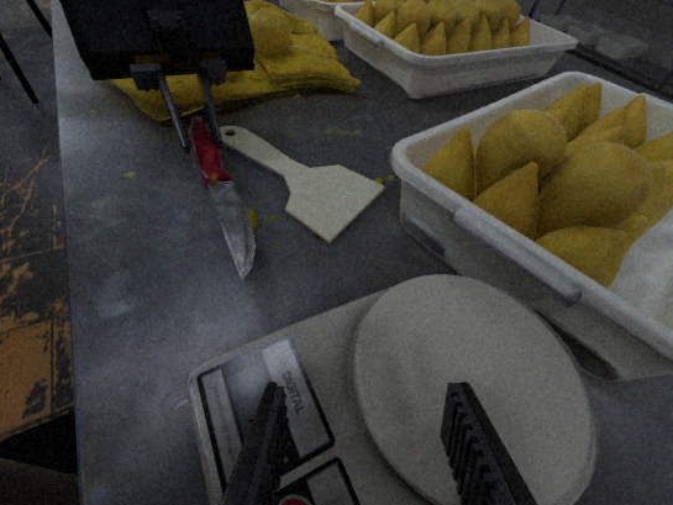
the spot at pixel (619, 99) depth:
42.6 cm.
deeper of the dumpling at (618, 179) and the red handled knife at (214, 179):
The red handled knife.
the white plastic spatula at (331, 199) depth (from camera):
34.2 cm.
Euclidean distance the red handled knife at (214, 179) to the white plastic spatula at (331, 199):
11.7 cm.
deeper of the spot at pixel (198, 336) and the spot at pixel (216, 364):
The spot at pixel (198, 336).
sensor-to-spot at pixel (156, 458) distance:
18.8 cm.
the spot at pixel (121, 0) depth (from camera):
27.5 cm.
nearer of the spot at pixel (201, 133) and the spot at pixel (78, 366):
The spot at pixel (78, 366).
